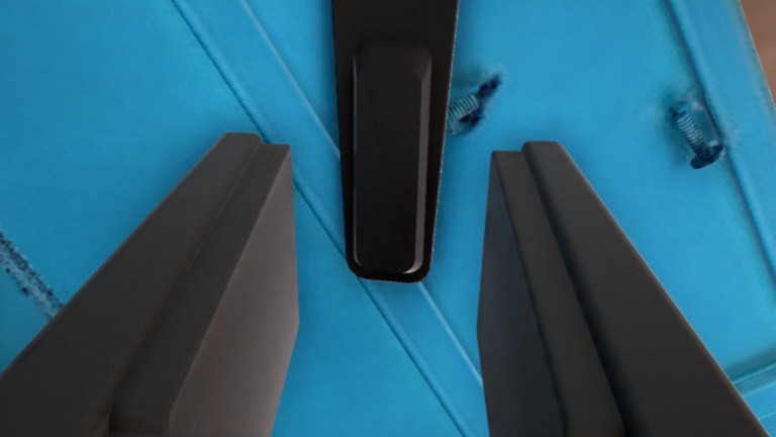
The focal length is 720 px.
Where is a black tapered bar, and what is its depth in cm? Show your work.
Position in the image: (400, 86)
Opposite edges: (339, 142), (444, 142)
Apparent size = 444 - 339 = 105 px
Physical size ≈ 1.2 cm
Depth = focal length * physical size / apparent size = 720 * 1.2 / 105 = 8.2 cm
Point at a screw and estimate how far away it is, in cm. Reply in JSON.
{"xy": [704, 148], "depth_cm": 8.4}
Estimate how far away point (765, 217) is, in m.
0.090
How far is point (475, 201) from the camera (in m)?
0.091
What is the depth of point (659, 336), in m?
0.042
